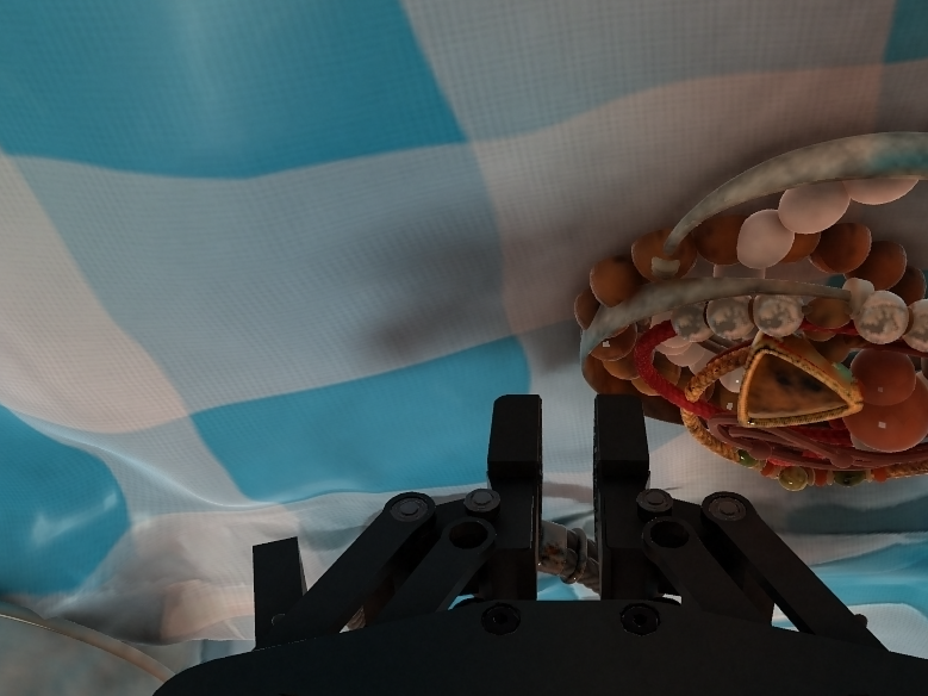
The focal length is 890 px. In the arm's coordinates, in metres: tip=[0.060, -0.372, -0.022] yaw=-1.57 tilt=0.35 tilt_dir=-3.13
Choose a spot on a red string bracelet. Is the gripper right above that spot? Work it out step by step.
Red string bracelet: at (654, 377)
Spot straight below the gripper: (566, 345)
Offset right in the picture ~ 0.015 m
Offset up in the picture ~ 0.002 m
Picture right, in the arm's axes = (cos(yaw), sin(yaw)) = (cos(-1.57), sin(-1.57)) = (0.001, -1.000)
Picture up, in the arm's axes = (-sin(yaw), cos(yaw)) = (1.000, 0.001)
Move = offset right * picture right + offset up * picture up = 0.015 * (0.001, -1.000) + 0.002 * (1.000, 0.001) = (0.002, -0.015) m
New position = tip + move = (0.060, -0.372) + (0.002, -0.015) = (0.062, -0.387) m
Length of the move = sqrt(0.002**2 + (-0.015)**2) = 0.015 m
Lined up (within 0.02 m)? 0.015 < 0.02, so yes
